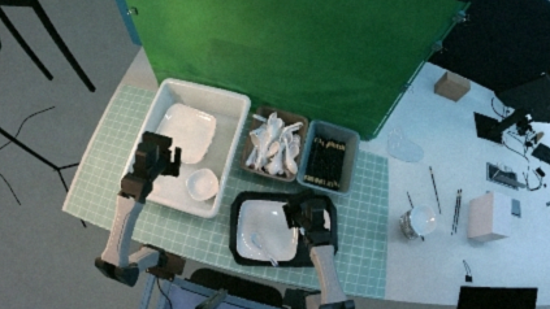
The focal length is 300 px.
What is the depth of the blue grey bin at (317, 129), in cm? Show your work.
Actual span ≈ 22.9 cm
Edges: (302, 151), (355, 164)
Apparent span = √((355 − 302)² + (164 − 151)²) = 55 px
Depth = focal length × actual span ÷ apparent span = 300 × 22.9 ÷ 55 = 124.9 cm
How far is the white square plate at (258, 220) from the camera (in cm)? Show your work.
Actual span ≈ 24.0 cm
Edges: (267, 201), (267, 260)
Apparent span = 260 − 201 = 59 px
Depth = focal length × actual span ÷ apparent span = 300 × 24.0 ÷ 59 = 122.0 cm
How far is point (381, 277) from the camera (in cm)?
117.9
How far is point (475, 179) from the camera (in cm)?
141.2
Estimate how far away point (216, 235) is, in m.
1.16
